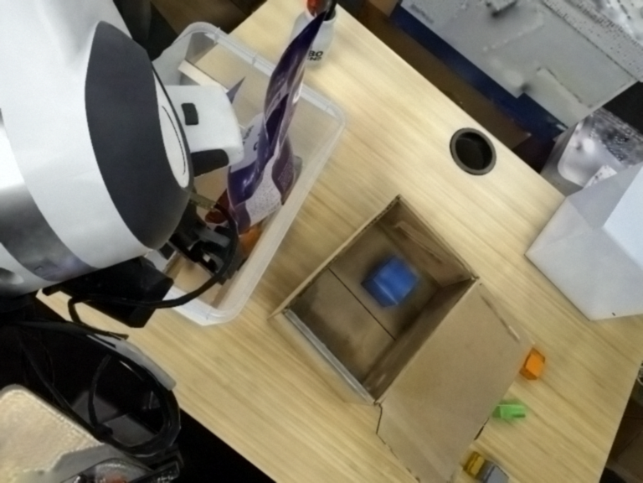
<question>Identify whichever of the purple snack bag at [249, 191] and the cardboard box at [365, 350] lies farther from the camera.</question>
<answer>The cardboard box is deeper.</answer>
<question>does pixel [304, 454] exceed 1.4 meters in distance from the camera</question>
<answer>No.</answer>
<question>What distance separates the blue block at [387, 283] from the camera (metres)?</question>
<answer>Estimated at 0.642 meters.</answer>
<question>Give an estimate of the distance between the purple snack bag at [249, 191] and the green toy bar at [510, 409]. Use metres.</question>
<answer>About 0.506 meters, straight-line.</answer>
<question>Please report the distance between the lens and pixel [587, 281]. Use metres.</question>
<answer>Approximately 0.728 meters.</answer>
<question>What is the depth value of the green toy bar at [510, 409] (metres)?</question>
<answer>It's 0.678 meters away.</answer>
